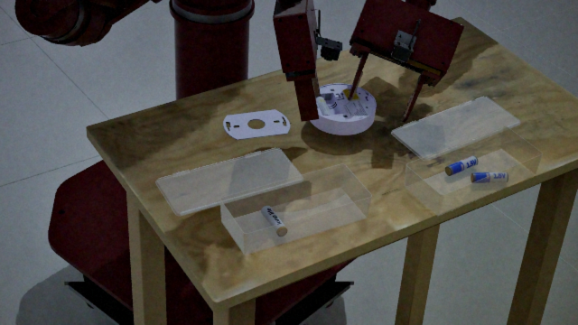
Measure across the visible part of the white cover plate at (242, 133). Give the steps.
Actual size ≈ 9.4 cm
Opposite edges: (224, 128), (287, 120)
Size in pixels = √((287 − 224)² + (128 − 120)²) = 64 px
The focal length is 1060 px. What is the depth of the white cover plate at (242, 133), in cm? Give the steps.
Distance from the camera = focal length × actual size / size in pixels = 1060 × 9.4 / 64 = 155.7 cm
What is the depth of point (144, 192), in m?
1.38
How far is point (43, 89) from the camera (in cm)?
280.1
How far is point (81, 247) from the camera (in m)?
1.99
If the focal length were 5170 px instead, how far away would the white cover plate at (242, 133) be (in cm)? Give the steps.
Distance from the camera = focal length × actual size / size in pixels = 5170 × 9.4 / 64 = 759.3 cm
